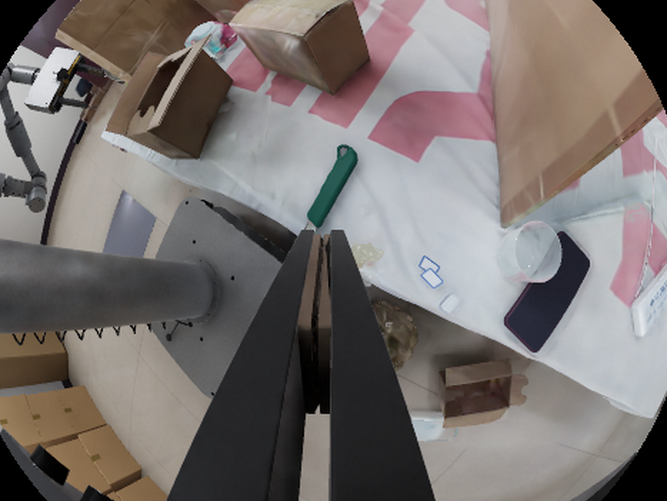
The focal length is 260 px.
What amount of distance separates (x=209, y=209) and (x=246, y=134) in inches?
13.09

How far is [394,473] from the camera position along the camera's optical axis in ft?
0.049

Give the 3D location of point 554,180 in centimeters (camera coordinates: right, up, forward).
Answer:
(18.6, 5.9, 15.2)

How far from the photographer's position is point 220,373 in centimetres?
61.0

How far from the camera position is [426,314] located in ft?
2.522

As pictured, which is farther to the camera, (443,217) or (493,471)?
(493,471)

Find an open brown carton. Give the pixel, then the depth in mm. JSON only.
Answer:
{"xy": [486, 386], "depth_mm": 671}

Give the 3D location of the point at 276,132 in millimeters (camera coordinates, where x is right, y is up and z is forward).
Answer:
(-100, 210, 411)

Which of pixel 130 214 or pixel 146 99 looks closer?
pixel 146 99

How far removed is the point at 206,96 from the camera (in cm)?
41.4

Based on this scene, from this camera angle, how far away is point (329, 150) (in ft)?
1.244

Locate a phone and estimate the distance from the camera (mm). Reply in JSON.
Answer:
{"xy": [542, 320], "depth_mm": 258}

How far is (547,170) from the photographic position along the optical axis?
0.161m

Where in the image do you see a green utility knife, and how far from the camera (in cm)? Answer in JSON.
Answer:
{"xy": [329, 191], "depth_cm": 35.4}

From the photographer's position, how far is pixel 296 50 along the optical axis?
30.0 cm

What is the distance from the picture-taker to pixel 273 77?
0.435 m

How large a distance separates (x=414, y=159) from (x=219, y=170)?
349 mm

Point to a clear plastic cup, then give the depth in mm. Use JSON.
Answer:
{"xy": [530, 261], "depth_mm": 275}

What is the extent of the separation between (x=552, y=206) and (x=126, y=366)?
6.782 ft

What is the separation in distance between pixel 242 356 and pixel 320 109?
1.464 feet

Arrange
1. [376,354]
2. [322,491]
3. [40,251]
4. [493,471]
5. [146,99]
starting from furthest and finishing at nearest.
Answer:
[322,491]
[493,471]
[146,99]
[40,251]
[376,354]
